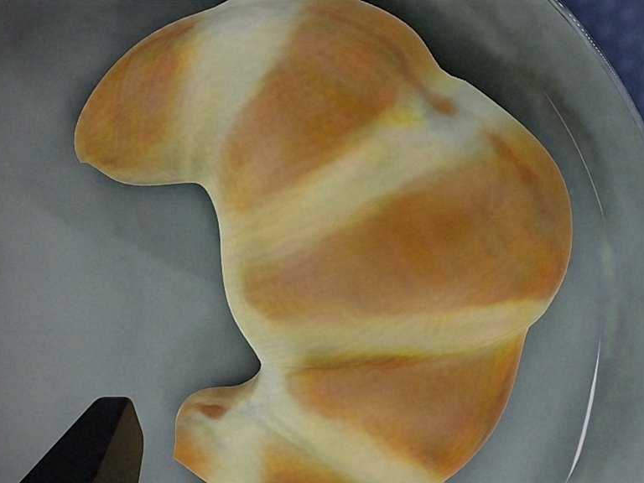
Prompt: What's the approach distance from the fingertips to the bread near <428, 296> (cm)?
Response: 2.6cm

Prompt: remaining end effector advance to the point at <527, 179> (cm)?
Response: 4.2cm

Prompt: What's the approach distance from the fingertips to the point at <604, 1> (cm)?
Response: 9.3cm

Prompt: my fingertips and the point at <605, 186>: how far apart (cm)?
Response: 7.8cm

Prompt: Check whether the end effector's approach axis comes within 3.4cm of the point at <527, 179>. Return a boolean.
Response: true

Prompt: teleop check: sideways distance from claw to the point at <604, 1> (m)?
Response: right by 0.038m

